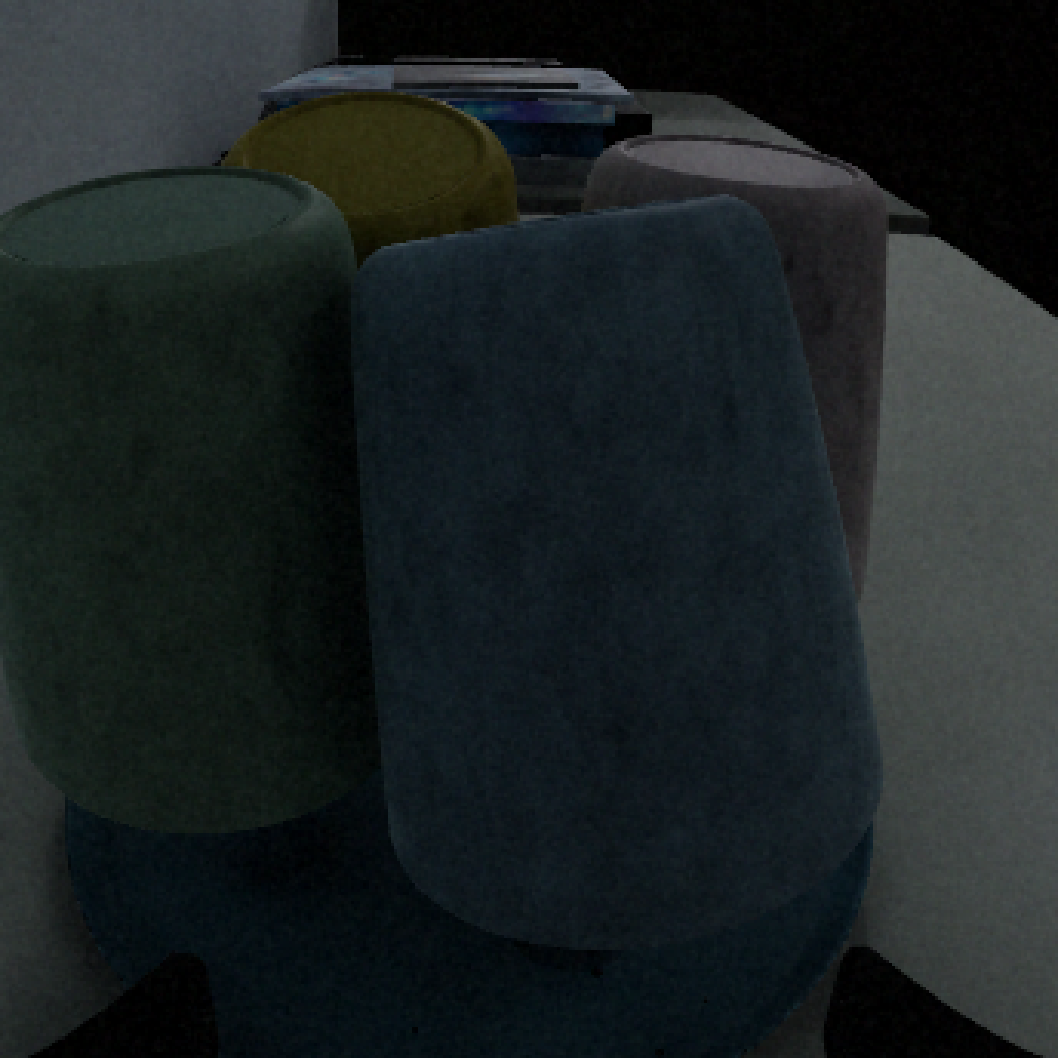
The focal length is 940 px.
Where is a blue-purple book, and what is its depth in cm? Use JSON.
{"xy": [558, 109], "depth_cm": 69.6}
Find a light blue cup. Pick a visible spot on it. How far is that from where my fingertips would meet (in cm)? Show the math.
Where the fingertips would meet: pixel (524, 1011), depth ≈ 13.0 cm
Light blue cup: pixel (552, 588), depth ≈ 9.7 cm
Ahead = object depth − fingertip depth = 9.7 − 13.0 = -3.3 cm
Right of the fingertips ≈ 0.2 cm
Down from the fingertips ≈ -7.6 cm
Straight-line distance = √(ahead² + right² + down²) = √((-3.3)² + 0.2² + (-7.6)²) = 8.3 cm
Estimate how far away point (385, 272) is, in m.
0.105
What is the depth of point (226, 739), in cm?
12.4
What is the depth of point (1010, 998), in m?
0.148
